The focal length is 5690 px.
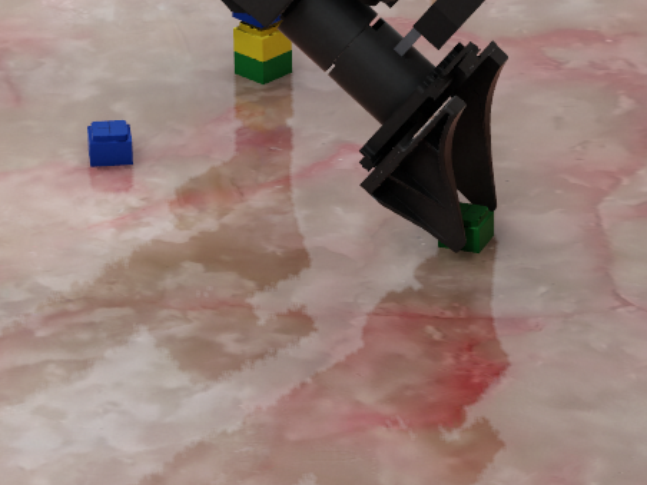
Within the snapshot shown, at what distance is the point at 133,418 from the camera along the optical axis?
12.719ft

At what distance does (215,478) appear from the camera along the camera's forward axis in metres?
3.798

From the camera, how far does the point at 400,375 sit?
3.927 m

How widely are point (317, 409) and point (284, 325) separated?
129 mm

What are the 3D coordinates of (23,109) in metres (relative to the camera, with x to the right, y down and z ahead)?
(-0.228, -0.101, 4.330)

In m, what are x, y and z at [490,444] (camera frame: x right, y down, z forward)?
(0.112, 0.136, 3.835)

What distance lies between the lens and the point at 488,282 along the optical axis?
13.297 feet

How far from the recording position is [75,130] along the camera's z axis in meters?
4.294

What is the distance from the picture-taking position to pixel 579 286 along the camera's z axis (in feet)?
13.269

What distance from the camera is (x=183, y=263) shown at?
160.94 inches

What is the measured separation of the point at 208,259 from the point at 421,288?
16.1 centimetres

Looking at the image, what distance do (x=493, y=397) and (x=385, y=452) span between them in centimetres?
10.8

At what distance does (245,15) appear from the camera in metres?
4.350

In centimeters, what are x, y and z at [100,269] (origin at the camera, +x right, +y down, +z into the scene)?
(-16.0, 2.0, 408.2)

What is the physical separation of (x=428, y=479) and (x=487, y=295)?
27.5 centimetres

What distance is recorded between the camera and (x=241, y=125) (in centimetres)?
429.8
